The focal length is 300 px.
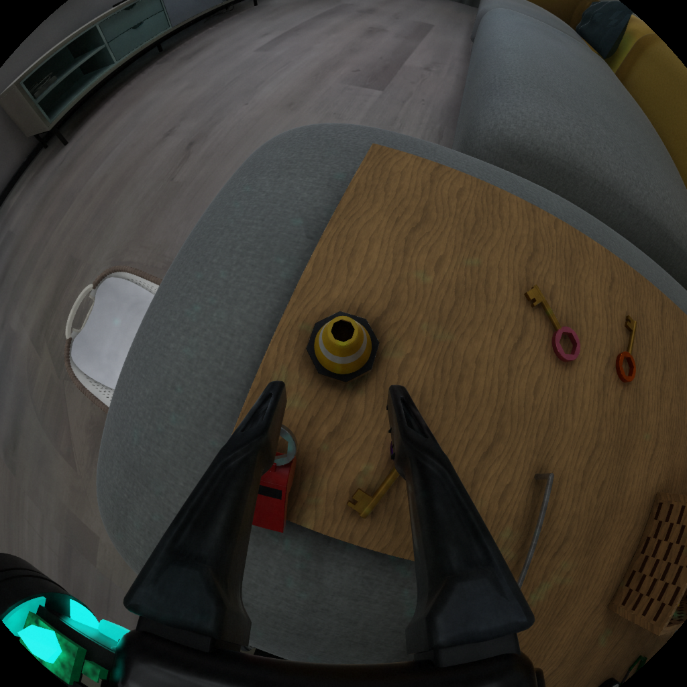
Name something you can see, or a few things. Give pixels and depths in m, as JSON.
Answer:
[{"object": "purple-headed key", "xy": [366, 500], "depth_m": 0.132}, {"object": "orange-headed key", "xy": [632, 325], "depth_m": 0.155}, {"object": "pink-headed key", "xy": [564, 330], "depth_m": 0.153}, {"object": "yellow cone", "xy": [336, 365], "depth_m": 0.136}]

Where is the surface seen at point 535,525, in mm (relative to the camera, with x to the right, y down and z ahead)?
(111, 105, 129)

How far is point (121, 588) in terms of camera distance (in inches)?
16.15

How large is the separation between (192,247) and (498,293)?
0.762 feet

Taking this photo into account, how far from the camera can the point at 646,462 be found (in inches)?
5.22

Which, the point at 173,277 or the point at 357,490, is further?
the point at 173,277

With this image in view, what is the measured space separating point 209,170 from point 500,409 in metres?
0.865

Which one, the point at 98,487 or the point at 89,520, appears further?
the point at 89,520

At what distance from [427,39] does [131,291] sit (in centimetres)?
176.5

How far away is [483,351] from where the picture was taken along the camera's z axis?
15.5 cm

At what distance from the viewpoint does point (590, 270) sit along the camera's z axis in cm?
17.0

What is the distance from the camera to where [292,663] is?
2.8cm

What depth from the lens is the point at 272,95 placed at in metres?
0.777

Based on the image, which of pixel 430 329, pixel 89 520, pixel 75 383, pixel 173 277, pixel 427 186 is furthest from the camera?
pixel 89 520

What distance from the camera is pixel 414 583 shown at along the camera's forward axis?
0.462 feet

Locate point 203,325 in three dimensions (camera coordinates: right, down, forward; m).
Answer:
(-0.095, -0.012, 0.190)

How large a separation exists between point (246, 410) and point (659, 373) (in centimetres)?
30.7

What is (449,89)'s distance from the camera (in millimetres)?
802
